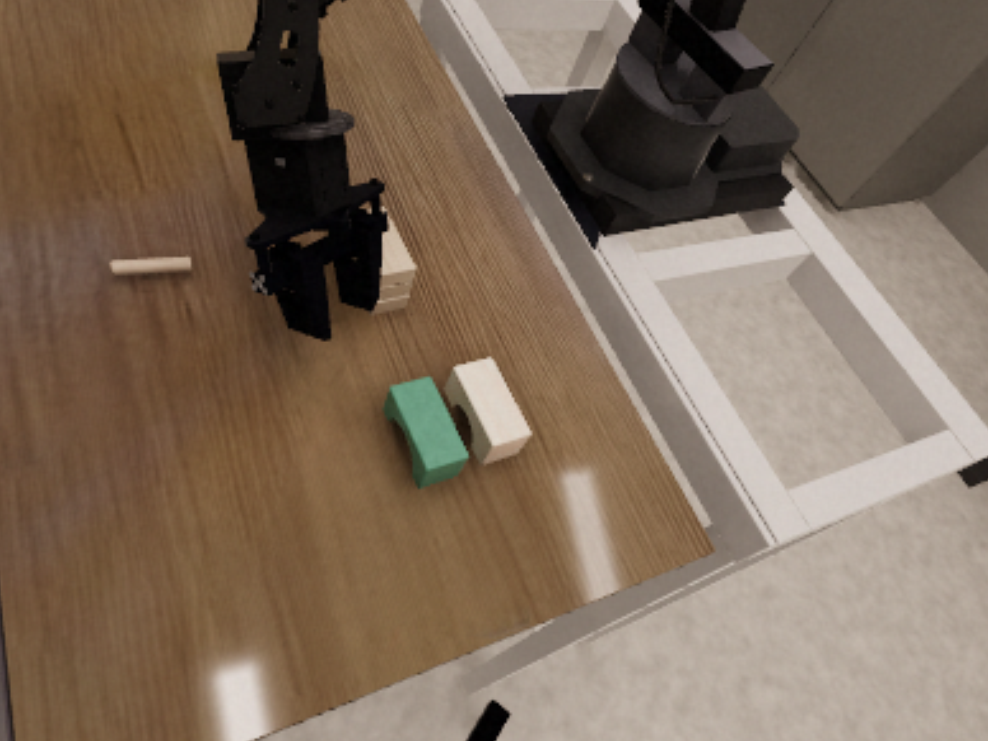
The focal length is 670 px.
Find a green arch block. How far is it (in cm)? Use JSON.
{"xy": [431, 459], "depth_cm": 39.0}
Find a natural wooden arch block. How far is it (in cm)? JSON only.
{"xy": [487, 406], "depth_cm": 41.9}
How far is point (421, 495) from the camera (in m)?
0.408
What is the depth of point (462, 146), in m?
0.587
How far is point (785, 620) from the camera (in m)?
1.285
